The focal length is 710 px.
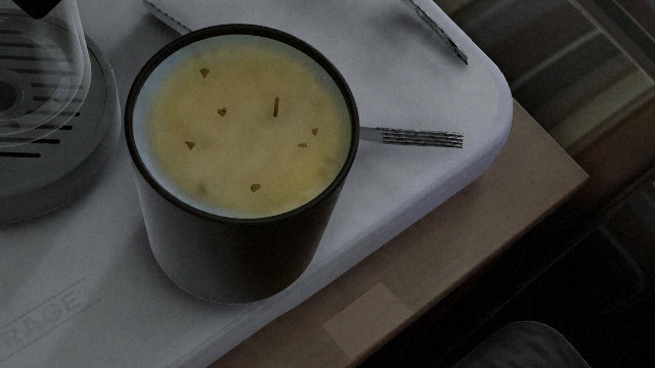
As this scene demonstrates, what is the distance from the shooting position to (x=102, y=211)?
344 mm

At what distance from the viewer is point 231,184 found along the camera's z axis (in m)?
0.257

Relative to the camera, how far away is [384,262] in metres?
0.402

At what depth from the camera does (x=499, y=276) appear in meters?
0.612

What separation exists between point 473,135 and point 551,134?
120 millimetres

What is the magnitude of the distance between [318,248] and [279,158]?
0.319 ft

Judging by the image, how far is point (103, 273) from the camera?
33.0 cm

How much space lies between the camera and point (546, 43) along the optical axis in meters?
0.515

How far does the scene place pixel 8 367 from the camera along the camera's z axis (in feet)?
1.002

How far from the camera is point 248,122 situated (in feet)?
0.886

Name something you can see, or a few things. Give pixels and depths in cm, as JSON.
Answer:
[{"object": "silver fork", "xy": [381, 134], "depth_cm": 36.4}, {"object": "coffee maker drip tray", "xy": [37, 193], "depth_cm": 31.7}, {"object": "dark brown tapered cup", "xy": [239, 133], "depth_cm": 26.7}]

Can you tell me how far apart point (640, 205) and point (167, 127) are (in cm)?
58.8

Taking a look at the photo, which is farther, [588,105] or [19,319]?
[588,105]

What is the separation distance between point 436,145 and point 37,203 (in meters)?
0.198

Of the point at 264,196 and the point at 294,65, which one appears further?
the point at 294,65

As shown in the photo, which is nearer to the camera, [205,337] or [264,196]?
[264,196]

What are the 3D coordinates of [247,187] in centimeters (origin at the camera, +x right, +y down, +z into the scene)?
(-2.9, 0.1, 25.7)

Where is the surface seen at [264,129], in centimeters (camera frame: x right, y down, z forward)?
(-2.4, -2.1, 27.0)
